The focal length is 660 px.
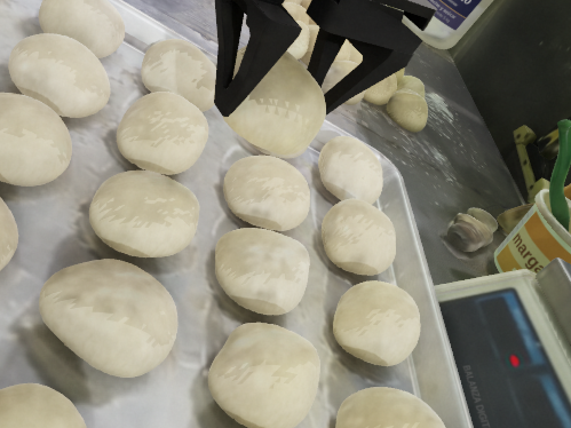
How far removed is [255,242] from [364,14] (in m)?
0.160

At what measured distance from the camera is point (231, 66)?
0.362 meters

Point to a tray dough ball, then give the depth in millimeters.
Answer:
[159,223], 379 millimeters

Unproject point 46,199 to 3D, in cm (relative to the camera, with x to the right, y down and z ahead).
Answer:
(-13.7, -0.8, 38.0)

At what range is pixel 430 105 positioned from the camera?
103.1 centimetres

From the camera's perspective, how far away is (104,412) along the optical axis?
1.007 feet

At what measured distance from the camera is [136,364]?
30.9 centimetres

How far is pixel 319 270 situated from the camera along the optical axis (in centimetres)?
49.1

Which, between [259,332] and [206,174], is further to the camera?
[206,174]

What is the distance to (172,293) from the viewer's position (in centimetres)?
38.5

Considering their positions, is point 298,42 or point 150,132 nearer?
point 150,132

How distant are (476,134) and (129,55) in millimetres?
675

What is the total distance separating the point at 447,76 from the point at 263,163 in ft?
2.767

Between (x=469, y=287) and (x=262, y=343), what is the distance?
242 millimetres

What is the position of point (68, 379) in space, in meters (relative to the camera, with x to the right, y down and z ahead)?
(-0.099, 0.075, 0.308)

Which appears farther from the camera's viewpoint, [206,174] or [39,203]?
[206,174]

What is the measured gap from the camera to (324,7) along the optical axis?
32.0cm

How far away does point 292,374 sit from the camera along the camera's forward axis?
13.24 inches
